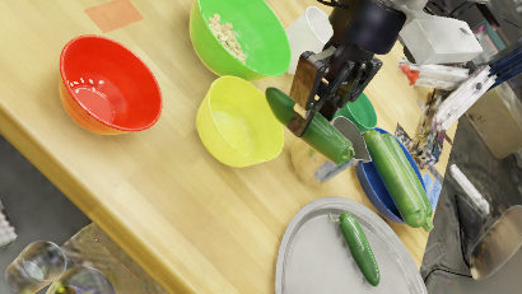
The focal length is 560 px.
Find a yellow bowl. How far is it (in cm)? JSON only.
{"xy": [233, 119], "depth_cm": 75.1}
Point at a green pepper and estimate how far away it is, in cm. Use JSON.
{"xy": [330, 145], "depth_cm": 63.2}
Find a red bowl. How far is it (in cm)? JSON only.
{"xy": [117, 106], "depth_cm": 61.1}
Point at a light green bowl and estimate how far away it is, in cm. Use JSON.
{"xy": [262, 37], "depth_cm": 81.3}
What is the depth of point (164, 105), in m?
0.67
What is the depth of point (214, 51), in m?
0.70
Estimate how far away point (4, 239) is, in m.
1.03
